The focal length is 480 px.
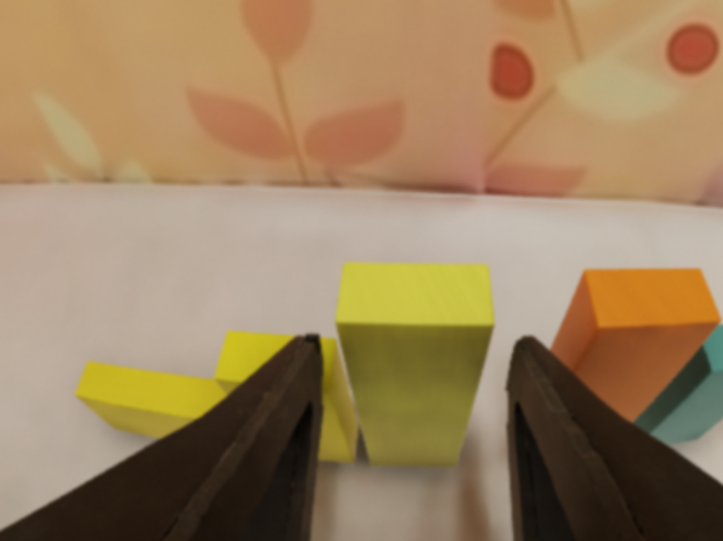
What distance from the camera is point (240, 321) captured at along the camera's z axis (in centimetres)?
19.6

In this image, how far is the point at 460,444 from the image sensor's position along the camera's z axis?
0.131m

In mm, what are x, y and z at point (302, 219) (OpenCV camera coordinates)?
(-29, -25, 233)

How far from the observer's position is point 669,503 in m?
0.041

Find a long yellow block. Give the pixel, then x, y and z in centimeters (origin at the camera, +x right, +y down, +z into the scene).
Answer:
[385,315], at (0.4, 0.8, 8.5)

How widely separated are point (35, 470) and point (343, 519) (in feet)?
0.413

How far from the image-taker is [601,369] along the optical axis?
3.58 inches

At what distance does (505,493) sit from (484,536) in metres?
0.017

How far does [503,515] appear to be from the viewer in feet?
0.450

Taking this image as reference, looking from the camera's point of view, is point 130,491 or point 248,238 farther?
point 248,238

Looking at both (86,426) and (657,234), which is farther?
(657,234)

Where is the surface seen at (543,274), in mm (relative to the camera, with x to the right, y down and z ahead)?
(79, 3, 199)

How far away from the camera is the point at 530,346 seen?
0.293 feet

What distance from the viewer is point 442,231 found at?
0.722 ft

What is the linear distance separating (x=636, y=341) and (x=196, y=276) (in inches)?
7.28

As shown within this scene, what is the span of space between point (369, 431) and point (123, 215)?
0.194 m

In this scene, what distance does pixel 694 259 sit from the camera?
7.65 inches
